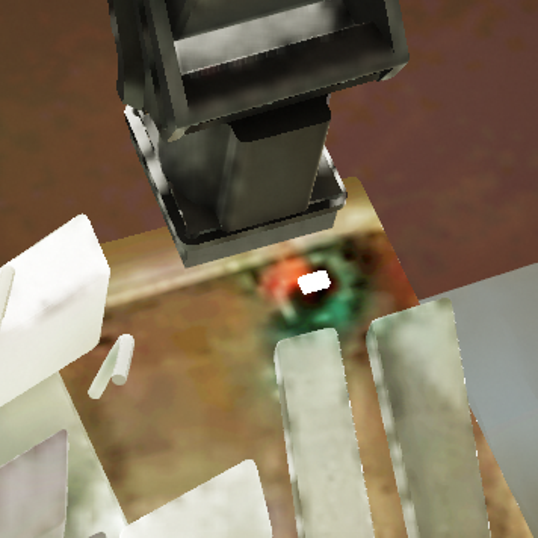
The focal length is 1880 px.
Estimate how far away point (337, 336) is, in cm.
89.8
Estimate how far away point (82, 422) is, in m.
0.86
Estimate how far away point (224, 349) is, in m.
0.89
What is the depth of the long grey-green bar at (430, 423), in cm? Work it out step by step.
Real size ≈ 4.0 cm
Edge pixels: (385, 431), (471, 416)
Size in pixels = √((471 − 385)² + (431 − 416)²) = 87 px
Distance from the camera = focal length × real size ÷ size in pixels = 1880 × 4.0 ÷ 87 = 86.4 cm
